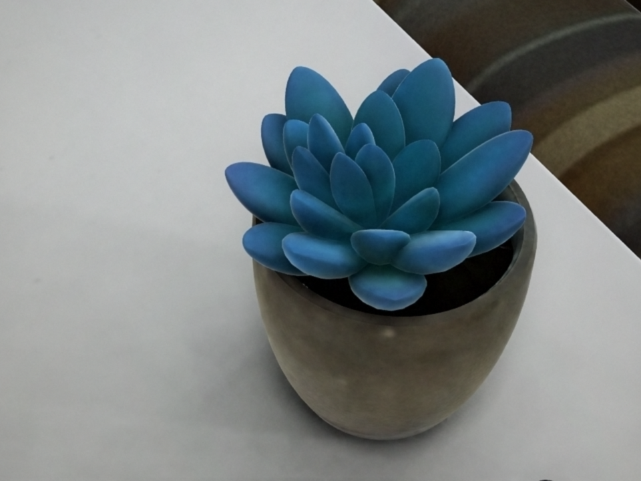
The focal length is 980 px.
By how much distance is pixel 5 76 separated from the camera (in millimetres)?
324

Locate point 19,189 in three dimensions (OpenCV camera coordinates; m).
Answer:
(-0.088, -0.015, 0.288)

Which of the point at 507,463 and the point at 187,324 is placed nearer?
the point at 507,463

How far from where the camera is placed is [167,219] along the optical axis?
0.280 m

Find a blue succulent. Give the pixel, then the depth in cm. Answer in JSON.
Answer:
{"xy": [414, 210], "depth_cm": 18.8}

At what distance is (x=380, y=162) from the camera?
7.24 inches

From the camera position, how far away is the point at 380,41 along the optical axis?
33.8cm

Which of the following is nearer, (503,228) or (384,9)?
(503,228)

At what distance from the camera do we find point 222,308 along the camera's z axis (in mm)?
258

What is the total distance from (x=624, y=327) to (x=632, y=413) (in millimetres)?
26

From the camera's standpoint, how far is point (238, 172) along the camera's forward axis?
7.76 inches

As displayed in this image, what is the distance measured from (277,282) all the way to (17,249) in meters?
0.107

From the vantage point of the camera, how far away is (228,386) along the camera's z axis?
241mm

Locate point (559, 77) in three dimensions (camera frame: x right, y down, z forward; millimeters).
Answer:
(97, -66, 404)

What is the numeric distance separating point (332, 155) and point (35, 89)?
16.8cm

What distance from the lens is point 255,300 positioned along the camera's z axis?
0.851ft

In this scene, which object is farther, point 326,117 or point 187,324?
point 187,324

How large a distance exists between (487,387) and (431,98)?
76mm
